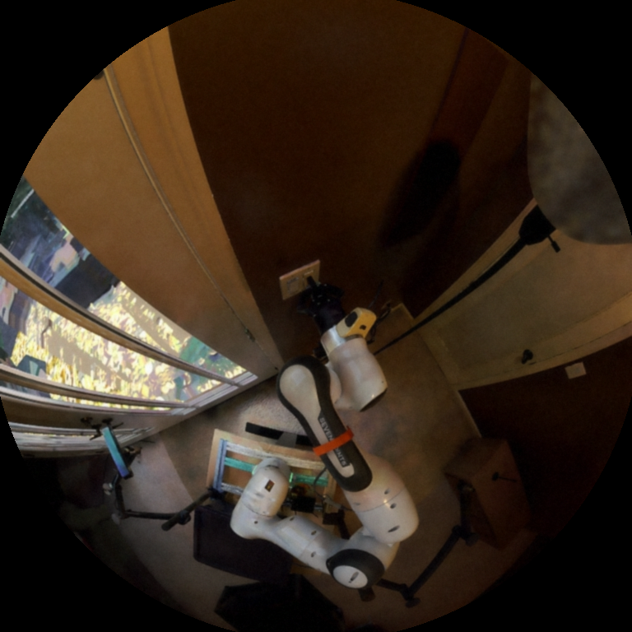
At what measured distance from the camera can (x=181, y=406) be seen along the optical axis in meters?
1.088

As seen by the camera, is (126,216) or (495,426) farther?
(495,426)

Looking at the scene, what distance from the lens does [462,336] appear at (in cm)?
134.6

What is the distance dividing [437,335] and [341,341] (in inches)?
58.63

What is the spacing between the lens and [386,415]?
1.575 metres

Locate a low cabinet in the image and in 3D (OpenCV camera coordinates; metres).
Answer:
[498,456], at (1.379, 1.062, 1.059)

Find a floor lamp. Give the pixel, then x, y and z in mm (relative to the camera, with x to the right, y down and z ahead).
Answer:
(531,230), at (307, -122, 198)

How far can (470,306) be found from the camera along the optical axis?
117.7 cm

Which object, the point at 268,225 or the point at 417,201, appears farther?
the point at 417,201

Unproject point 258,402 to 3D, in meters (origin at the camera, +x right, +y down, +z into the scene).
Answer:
(-0.432, 0.656, 1.574)

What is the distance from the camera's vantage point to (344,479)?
11.24 inches

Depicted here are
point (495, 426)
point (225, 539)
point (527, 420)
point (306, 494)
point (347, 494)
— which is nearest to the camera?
point (347, 494)

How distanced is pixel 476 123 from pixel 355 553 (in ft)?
3.099

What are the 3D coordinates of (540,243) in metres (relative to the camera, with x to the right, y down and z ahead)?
(0.979, -0.314, 0.592)

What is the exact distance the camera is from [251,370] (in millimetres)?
1178

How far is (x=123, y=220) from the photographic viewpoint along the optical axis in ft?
0.644

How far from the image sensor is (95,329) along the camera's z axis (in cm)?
29.3

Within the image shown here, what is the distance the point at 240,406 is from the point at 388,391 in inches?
45.38

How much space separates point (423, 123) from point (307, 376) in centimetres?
52.2
